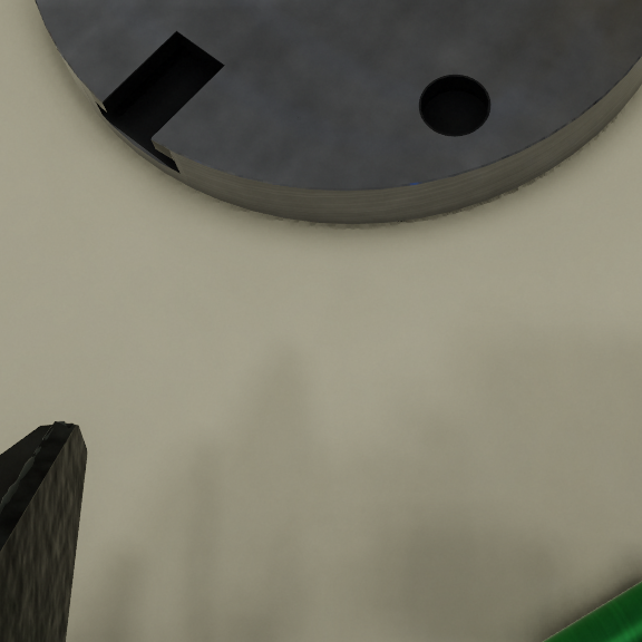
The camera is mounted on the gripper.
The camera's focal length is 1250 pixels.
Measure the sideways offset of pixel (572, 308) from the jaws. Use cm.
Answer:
Right by 2.1 cm.
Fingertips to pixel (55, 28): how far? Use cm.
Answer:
Around 14.7 cm.
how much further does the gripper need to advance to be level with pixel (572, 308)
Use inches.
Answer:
Around 3.1 in.
